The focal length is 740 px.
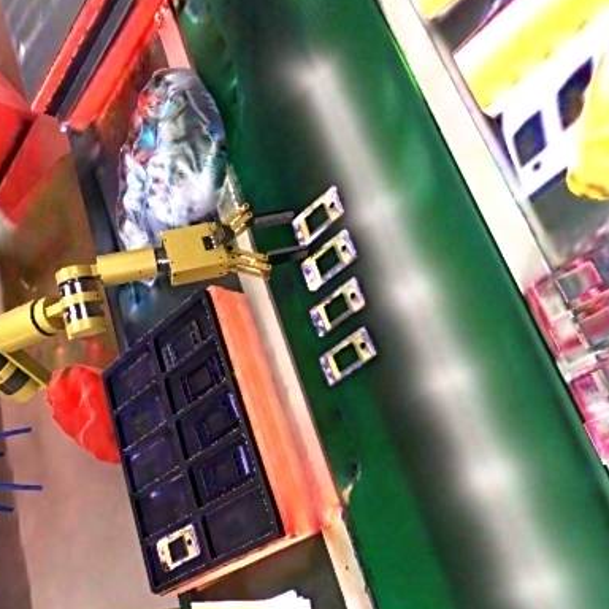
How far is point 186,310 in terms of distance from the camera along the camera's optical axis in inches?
51.06

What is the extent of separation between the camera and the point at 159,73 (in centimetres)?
151.9

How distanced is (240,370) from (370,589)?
15.59 inches

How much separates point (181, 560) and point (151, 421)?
263 mm

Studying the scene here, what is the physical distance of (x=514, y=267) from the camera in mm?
1009

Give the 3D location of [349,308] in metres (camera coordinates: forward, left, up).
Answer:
(1.178, -0.067, -0.008)

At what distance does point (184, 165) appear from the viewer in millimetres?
1403

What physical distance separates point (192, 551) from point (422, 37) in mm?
887

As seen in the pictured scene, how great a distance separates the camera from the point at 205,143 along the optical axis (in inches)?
54.81

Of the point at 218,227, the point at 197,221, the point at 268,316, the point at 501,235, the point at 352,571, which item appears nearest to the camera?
the point at 501,235

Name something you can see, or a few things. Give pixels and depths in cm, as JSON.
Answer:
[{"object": "orange-red block", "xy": [268, 409], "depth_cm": 121.8}, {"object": "black tray", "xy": [157, 433], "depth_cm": 130.7}]

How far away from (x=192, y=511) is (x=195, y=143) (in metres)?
0.68

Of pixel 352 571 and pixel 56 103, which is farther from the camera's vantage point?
pixel 56 103

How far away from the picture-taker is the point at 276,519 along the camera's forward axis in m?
1.09

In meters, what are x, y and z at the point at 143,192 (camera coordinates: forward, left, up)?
(1.481, 0.327, 0.225)

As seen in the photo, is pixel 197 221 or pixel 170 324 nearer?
pixel 170 324

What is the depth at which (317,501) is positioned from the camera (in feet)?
3.81

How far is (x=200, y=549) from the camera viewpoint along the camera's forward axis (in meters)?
1.20
